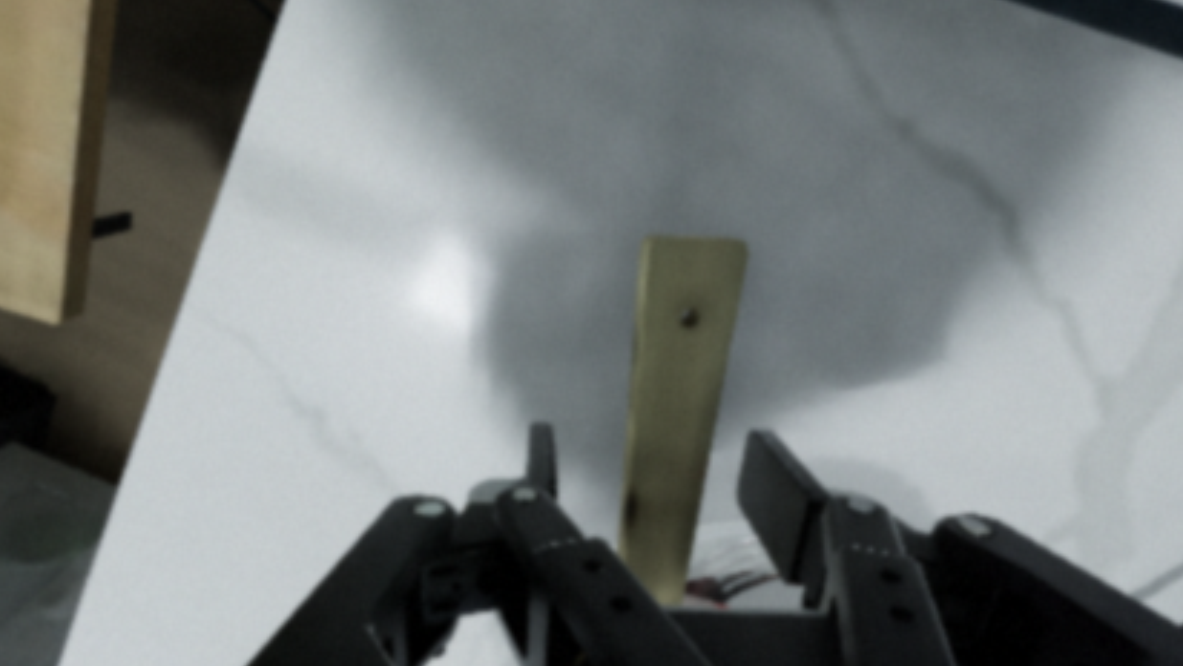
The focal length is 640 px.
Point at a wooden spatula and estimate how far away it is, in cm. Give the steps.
Location: (693, 354)
Edges: (629, 408), (714, 424)
Apparent size = sqrt((714 - 629)^2 + (424 - 408)^2) = 86 px
True size ≈ 2.3 cm
Depth = focal length * true size / apparent size = 640 * 2.3 / 86 = 17.1 cm
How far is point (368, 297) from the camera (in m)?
0.21
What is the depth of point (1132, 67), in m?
0.18
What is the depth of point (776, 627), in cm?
9.6
